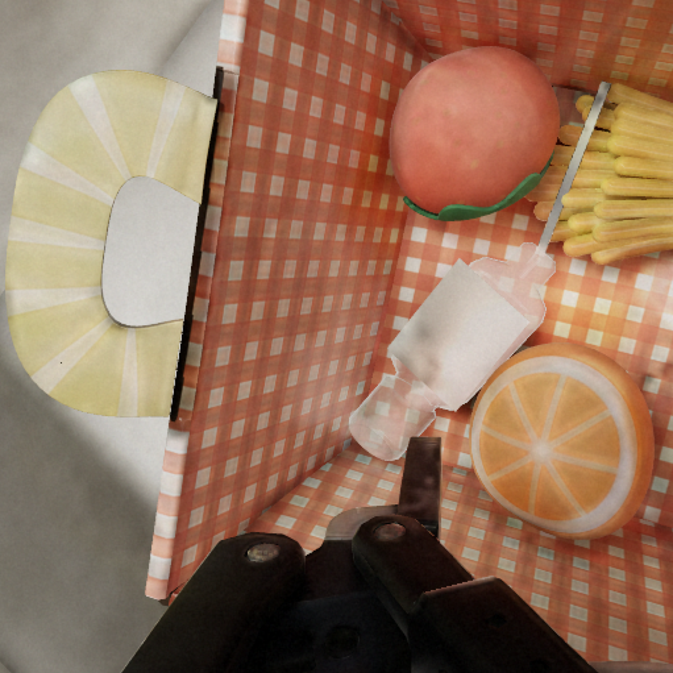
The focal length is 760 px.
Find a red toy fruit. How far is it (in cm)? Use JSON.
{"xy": [466, 116], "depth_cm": 19.8}
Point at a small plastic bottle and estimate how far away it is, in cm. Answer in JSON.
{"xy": [498, 308], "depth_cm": 23.3}
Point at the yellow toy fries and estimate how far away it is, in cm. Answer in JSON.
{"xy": [618, 195], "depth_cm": 22.4}
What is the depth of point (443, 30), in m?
0.218
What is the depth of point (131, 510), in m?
0.300
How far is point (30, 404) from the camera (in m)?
0.303
